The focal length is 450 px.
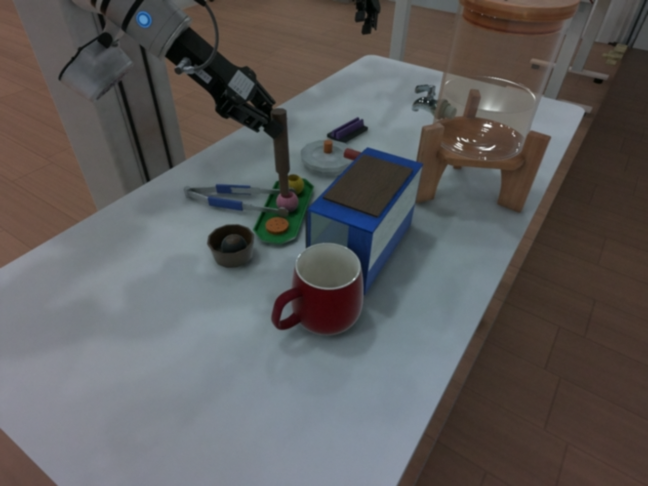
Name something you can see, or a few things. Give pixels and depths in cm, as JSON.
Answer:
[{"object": "red cup", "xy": [313, 296], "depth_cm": 51.2}, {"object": "clear water dispenser jar", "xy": [481, 122], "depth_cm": 64.1}, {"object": "pestle", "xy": [282, 172], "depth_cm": 57.6}, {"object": "brown slab", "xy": [364, 180], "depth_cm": 60.8}]

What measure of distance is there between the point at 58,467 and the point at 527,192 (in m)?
0.72

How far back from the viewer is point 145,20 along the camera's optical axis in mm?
450

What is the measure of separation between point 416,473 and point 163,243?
35.25 inches

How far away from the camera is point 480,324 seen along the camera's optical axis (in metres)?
1.51

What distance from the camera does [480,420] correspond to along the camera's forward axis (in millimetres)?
1256

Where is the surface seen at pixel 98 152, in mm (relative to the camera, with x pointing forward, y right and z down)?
(981, -495, -199)

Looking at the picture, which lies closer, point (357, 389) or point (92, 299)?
point (357, 389)

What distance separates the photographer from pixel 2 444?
46.31 inches

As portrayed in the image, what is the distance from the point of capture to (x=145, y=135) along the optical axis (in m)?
1.01

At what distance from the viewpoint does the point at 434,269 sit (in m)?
0.65

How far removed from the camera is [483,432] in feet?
4.04

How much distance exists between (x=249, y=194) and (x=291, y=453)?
44.5cm

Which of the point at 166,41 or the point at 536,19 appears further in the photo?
the point at 536,19

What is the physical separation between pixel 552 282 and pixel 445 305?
126.1cm

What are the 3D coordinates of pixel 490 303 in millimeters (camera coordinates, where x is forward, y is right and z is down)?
(1578, 588, 214)

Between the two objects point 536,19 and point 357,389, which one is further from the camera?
point 536,19

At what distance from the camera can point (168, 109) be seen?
3.446ft
